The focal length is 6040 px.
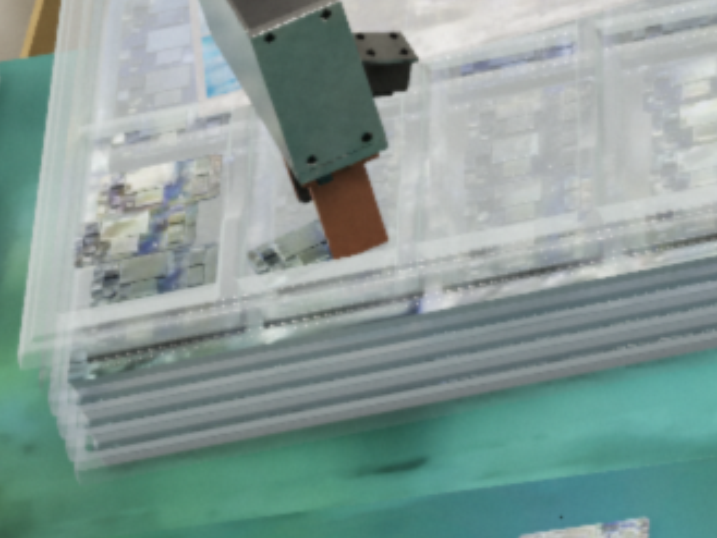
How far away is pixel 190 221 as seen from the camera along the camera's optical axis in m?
2.83

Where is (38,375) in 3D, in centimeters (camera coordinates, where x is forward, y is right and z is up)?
(289.0, -15.3, -5.1)

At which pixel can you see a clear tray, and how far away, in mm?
[511,284], 2734 mm

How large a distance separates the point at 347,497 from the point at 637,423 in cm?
13.6

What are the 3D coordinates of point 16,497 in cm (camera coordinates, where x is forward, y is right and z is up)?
(281.6, -16.0, -10.7)

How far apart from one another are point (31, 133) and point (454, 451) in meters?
0.40

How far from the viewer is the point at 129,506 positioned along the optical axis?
9.146ft

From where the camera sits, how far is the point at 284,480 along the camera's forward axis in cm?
277.2

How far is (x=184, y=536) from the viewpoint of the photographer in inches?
108.60

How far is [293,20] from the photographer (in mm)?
2646

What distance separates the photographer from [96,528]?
2.78 m

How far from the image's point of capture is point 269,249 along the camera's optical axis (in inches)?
109.88

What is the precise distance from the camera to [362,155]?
2.69m
